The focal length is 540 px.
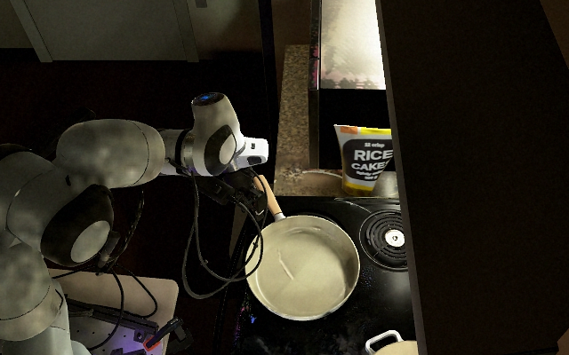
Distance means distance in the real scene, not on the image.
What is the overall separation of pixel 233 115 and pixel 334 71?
0.43m

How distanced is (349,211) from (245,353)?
488mm

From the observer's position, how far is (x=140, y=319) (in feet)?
4.33

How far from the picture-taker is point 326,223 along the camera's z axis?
1.42m

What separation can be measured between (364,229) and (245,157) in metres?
0.47

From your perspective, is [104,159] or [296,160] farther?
[296,160]

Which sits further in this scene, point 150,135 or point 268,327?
point 268,327

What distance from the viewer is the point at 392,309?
1.33 meters

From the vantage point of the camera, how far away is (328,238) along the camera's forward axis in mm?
1443

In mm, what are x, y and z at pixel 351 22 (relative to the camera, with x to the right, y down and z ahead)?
(199, -461, 1600)

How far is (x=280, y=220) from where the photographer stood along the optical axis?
142.3 cm

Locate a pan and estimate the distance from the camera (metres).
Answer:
(312, 281), 1.368 metres

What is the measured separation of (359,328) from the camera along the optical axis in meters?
1.30

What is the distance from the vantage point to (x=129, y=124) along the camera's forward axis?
841mm

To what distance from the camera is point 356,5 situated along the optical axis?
1654 mm

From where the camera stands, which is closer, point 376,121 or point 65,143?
point 65,143

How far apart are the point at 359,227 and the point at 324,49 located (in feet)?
1.68

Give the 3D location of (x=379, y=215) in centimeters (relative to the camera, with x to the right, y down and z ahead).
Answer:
(26.5, 10.6, 150.5)
